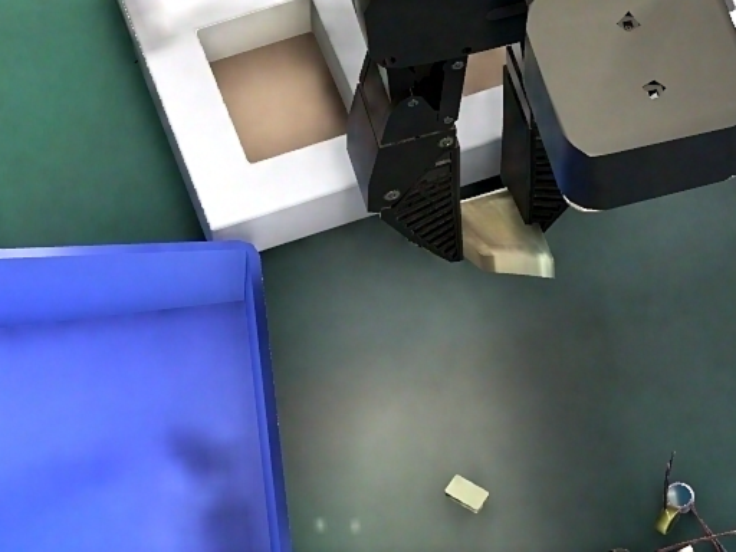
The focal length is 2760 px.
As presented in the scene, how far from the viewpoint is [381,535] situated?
87.9 centimetres

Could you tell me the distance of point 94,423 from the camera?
900 millimetres

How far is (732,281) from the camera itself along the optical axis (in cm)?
92.1

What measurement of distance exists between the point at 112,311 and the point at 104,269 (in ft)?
0.08

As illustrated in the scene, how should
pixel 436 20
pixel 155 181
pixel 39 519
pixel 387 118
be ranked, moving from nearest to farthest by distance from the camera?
pixel 436 20 < pixel 387 118 < pixel 39 519 < pixel 155 181

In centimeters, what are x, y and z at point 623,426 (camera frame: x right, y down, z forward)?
(8.3, 4.9, 89.5)

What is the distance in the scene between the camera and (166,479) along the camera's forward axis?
889 mm

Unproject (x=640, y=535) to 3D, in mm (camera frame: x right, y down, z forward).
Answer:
(86, 82, 875)

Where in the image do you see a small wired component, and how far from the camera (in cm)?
(663, 519), 86.8 cm

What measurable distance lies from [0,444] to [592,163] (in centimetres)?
31.6

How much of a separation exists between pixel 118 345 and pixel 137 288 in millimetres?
20

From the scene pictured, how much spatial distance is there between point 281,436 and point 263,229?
71mm

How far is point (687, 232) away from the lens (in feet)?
3.06

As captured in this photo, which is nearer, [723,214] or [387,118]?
[387,118]

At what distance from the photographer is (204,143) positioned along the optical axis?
36.48 inches

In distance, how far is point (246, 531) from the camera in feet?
2.88

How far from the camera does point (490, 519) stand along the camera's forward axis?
0.88 meters

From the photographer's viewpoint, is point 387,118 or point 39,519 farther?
point 39,519
